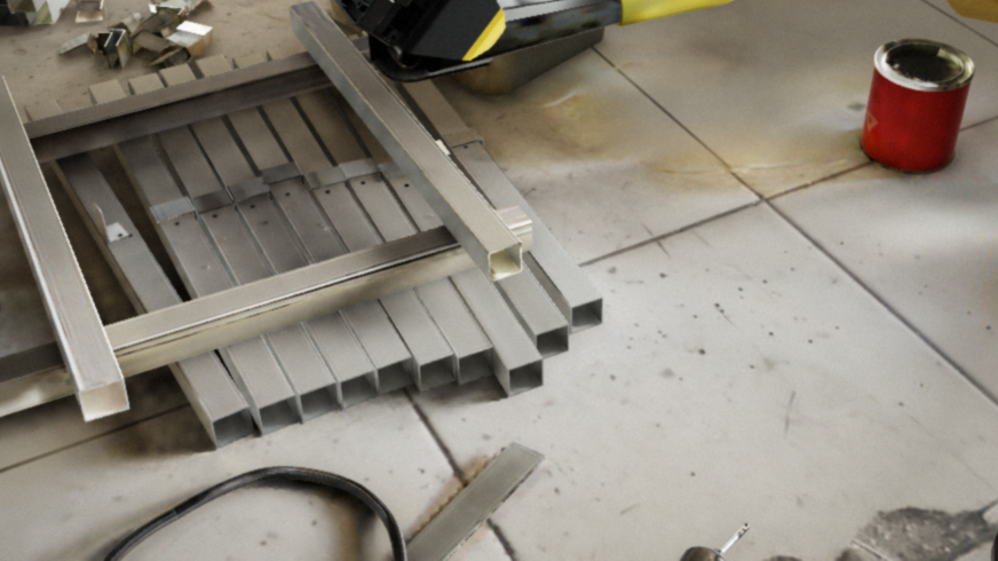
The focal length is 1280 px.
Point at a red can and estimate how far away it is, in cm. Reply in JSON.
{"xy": [929, 136], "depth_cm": 91.8}
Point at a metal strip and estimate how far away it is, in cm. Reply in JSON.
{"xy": [515, 469], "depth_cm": 71.2}
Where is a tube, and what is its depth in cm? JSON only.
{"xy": [255, 88], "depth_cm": 95.9}
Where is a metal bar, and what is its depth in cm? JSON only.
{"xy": [74, 171], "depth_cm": 90.3}
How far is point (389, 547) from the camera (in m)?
0.674
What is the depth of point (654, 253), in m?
0.867
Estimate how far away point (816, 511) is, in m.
0.693
